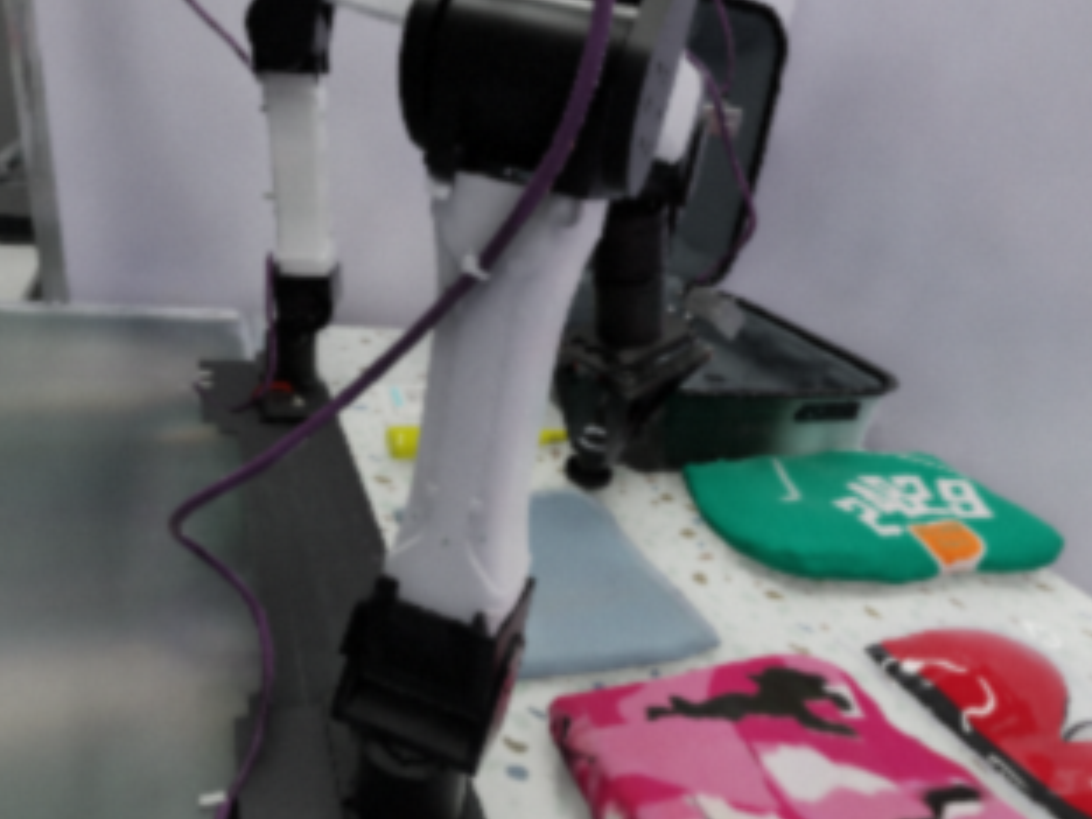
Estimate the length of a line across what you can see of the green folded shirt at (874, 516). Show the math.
Physical size ≈ 38.2 cm
Edge pixels: (697, 508), (1052, 525)
Apparent size = √((1052 − 697)² + (525 − 508)²) = 355 px
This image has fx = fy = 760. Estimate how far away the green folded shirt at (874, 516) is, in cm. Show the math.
Distance = focal length × physical size / apparent size = 760 × 38.2 / 355 = 81.8 cm
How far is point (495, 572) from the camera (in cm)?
34.7
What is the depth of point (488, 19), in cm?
26.7
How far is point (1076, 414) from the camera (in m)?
0.833
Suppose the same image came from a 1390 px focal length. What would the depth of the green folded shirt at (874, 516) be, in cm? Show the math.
Distance = focal length × physical size / apparent size = 1390 × 38.2 / 355 = 149.6 cm
